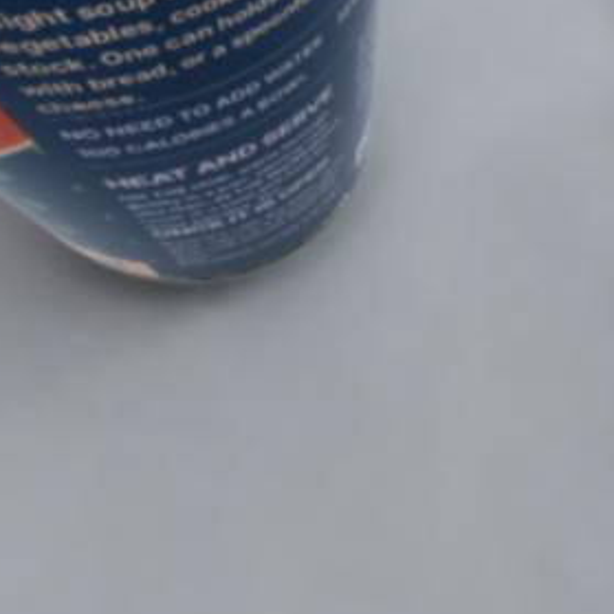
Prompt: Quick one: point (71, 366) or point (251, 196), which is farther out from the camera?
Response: point (71, 366)

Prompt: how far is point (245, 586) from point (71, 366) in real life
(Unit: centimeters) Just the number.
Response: 6.0

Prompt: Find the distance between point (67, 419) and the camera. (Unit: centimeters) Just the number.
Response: 16.0

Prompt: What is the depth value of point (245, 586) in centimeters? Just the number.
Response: 15.1

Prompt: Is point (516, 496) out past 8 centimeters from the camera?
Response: Yes

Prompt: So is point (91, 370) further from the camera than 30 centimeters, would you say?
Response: No

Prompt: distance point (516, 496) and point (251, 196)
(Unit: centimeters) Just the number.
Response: 9.1

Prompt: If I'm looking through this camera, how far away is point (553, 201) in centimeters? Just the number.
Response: 16.3

